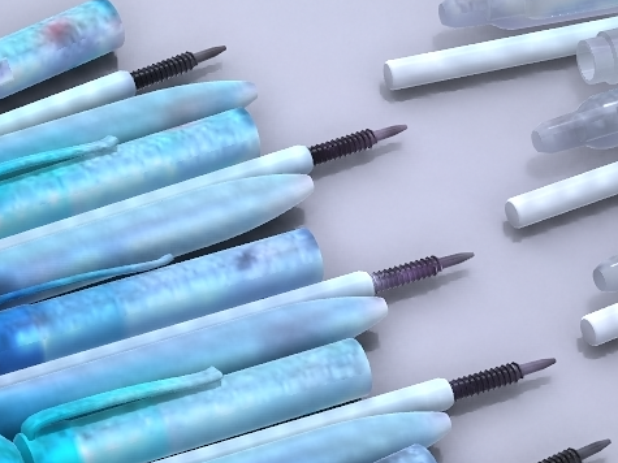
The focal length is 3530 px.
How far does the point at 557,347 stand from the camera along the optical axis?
0.658 metres

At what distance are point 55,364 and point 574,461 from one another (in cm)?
9.5

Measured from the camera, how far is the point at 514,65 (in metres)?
0.711

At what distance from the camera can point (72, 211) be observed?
667 millimetres

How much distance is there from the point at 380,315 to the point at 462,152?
0.056 metres

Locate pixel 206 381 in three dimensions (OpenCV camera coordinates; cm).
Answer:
(-1.8, 2.7, 62.8)

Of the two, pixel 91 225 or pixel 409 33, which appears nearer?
pixel 91 225

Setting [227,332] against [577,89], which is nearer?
[227,332]

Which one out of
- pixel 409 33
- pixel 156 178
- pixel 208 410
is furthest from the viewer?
pixel 409 33

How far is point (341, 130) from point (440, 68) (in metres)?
0.025

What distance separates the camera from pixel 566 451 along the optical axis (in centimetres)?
63.3

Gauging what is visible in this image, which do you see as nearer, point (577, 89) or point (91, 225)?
point (91, 225)

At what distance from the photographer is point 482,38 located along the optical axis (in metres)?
0.720

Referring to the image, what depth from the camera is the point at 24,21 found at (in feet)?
2.342

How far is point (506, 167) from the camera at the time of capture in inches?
27.27

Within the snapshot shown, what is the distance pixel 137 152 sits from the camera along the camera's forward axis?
0.672 meters

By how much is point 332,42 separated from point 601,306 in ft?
0.288

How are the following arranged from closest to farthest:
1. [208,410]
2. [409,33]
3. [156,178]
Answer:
[208,410] → [156,178] → [409,33]

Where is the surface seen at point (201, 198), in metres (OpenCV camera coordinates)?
(-0.020, -0.006, 0.664)

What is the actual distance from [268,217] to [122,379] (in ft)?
0.182

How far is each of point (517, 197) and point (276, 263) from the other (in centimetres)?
5.3

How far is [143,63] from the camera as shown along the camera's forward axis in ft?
2.321

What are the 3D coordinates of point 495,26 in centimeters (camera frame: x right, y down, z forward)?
(3.8, -4.2, 72.3)
